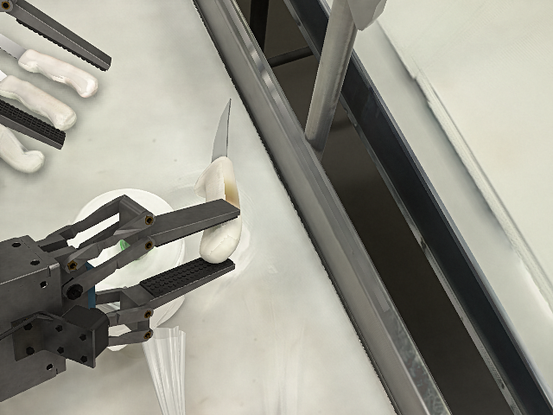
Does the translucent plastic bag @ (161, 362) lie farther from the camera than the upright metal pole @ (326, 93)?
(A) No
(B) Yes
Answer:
A
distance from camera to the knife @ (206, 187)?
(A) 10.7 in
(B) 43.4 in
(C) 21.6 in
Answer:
C
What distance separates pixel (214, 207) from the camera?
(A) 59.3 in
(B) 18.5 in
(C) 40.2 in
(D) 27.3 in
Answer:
B
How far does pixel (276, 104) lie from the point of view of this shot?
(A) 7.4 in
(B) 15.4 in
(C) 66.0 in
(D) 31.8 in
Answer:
D
